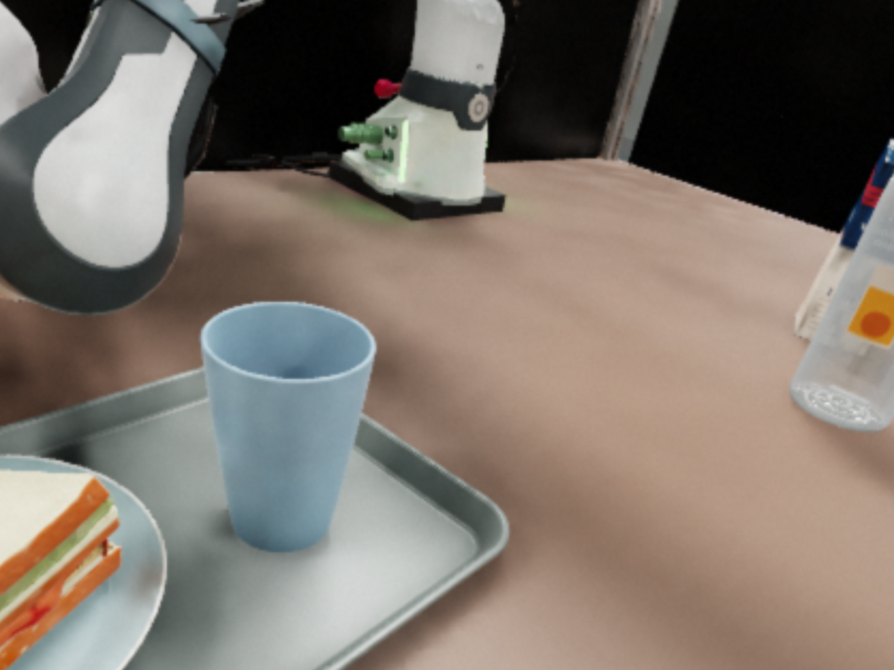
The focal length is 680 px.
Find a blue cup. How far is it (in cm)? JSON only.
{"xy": [302, 403], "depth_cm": 29.7}
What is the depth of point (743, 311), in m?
0.783
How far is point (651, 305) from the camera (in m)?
0.758
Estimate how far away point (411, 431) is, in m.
0.480
